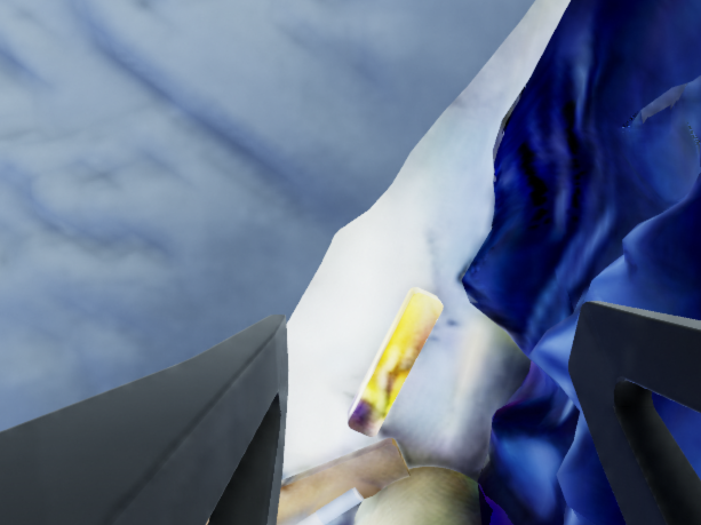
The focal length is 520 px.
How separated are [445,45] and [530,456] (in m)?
0.191

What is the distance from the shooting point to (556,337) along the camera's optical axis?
17.9cm

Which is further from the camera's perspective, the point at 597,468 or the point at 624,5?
the point at 624,5

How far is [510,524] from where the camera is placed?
25.9 cm

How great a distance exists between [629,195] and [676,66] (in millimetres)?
52

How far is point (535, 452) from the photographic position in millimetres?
249

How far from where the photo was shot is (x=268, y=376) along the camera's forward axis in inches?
2.68

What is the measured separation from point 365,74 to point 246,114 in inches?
1.63

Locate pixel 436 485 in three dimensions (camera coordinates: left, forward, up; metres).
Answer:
(-0.047, 0.288, -0.123)

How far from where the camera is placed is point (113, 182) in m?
0.153

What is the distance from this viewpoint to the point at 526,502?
26.6cm

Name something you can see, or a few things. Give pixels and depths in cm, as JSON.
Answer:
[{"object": "long yellow block", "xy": [379, 380], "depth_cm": 28.1}, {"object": "long brown bar", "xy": [382, 471], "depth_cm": 29.8}]

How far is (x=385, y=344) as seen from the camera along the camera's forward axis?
0.280 metres

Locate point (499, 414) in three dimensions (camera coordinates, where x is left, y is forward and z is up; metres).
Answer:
(-0.078, 0.276, -0.080)

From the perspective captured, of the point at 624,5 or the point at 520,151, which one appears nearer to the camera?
the point at 624,5

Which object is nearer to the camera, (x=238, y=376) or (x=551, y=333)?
(x=238, y=376)

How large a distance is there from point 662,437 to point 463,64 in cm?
14.2

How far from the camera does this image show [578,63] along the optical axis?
0.228 metres
